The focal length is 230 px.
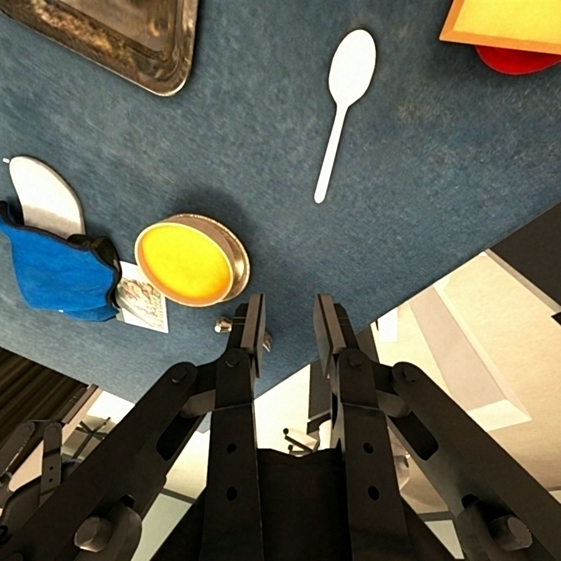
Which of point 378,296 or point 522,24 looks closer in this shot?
point 522,24

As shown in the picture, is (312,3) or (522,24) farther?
(312,3)

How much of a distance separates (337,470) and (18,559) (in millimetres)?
71

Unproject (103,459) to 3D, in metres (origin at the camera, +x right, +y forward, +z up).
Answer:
(-0.048, 0.063, -0.048)

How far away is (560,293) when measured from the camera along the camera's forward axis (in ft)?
1.023

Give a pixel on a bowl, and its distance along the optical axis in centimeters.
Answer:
(194, 274), 29.7 centimeters

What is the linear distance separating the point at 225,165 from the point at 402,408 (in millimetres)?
267

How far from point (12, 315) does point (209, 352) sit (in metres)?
0.414

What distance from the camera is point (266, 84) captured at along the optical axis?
21.4 cm

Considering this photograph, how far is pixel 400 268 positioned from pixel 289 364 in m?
0.269

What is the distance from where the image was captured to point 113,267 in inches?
13.44

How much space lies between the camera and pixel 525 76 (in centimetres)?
18.9

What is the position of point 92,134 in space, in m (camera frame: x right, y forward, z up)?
(-0.207, 0.259, 0.161)

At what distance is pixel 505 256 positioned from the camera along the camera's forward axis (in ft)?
1.313

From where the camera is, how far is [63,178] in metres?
0.294

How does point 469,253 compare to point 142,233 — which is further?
point 469,253

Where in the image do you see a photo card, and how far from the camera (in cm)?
(143, 304), 40.4 cm

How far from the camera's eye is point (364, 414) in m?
0.068

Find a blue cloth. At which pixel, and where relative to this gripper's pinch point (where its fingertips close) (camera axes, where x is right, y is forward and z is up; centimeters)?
[80, 268], offset (-29.0, 20.9, 3.5)

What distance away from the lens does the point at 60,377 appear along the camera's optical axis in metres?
0.849

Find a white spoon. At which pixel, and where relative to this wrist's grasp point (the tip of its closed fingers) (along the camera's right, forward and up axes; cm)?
(361,51), offset (6.0, 6.2, 20.1)
